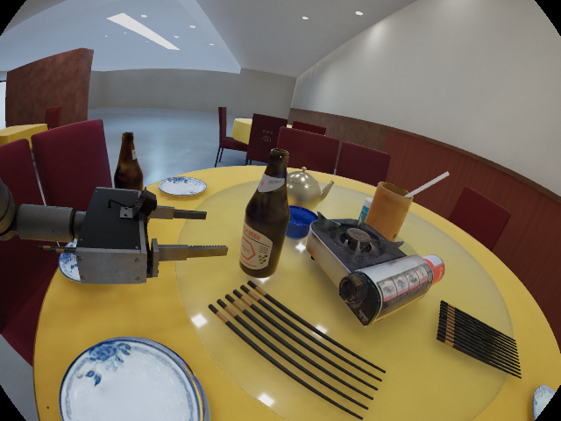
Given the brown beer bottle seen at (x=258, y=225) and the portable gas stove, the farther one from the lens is the portable gas stove.
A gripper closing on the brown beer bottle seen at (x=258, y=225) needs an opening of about 7.0 cm.
